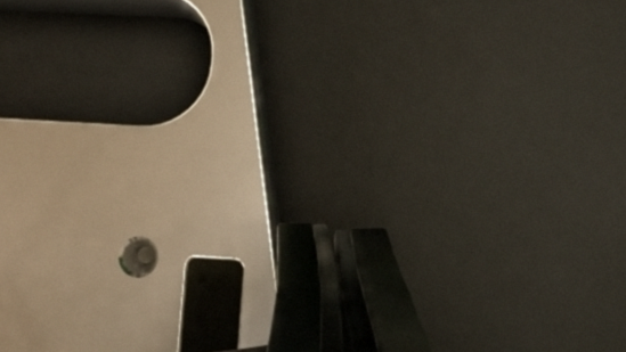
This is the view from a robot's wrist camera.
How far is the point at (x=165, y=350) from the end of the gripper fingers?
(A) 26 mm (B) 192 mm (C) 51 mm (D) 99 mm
(C)
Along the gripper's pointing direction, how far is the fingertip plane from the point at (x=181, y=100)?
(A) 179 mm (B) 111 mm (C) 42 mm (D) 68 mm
(D)
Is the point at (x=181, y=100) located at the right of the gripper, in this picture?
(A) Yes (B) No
(B)
